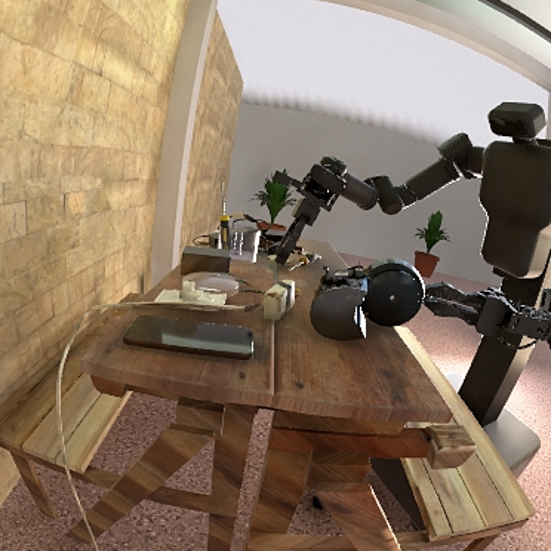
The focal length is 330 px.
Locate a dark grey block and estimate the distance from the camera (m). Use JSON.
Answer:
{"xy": [196, 256], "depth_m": 0.684}

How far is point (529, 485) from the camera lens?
99.0cm

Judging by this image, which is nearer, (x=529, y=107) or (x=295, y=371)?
(x=295, y=371)

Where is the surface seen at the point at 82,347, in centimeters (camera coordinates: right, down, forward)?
(-61.5, 22.0, 90.4)

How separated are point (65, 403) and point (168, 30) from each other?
6.284ft

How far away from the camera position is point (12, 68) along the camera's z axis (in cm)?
55.9

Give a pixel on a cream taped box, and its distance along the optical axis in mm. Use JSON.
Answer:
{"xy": [282, 296], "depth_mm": 529}

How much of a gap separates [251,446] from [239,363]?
3.139 ft

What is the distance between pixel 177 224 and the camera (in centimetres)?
205.0

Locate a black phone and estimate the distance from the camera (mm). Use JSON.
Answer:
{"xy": [157, 328], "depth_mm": 430}

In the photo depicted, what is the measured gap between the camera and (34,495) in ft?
1.994

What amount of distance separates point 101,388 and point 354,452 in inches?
15.76

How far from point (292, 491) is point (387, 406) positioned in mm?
234

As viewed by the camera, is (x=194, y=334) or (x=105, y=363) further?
(x=194, y=334)

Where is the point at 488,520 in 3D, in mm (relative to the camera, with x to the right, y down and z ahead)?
(485, 533, 479)

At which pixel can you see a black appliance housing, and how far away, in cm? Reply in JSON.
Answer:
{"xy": [341, 308], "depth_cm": 49.2}

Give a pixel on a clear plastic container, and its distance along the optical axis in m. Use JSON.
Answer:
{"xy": [231, 240], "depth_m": 0.833}

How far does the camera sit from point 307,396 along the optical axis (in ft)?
1.174

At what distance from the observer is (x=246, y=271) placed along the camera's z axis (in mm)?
792

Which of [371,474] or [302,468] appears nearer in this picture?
[302,468]

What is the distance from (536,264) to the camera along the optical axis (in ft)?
2.332

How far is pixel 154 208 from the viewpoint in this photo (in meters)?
1.985
